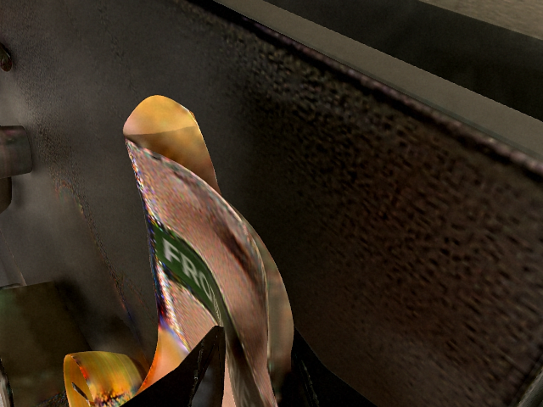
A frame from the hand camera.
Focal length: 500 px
Looking through the camera, the point at (281,6) is about 122.8 cm away.
Looking through the camera, the point at (60,114) is about 53.9 cm away.
Looking through the camera, the point at (443,361) is about 19.6 cm away.
Looking through the camera, the point at (241,304) is about 13.5 cm away.
Looking through the camera, the point at (45,101) is about 57.7 cm away.
Looking through the camera, the point at (59,158) is about 57.5 cm away.
The actual distance between the point at (281,6) and the point at (2,247) is close to 87.6 cm.
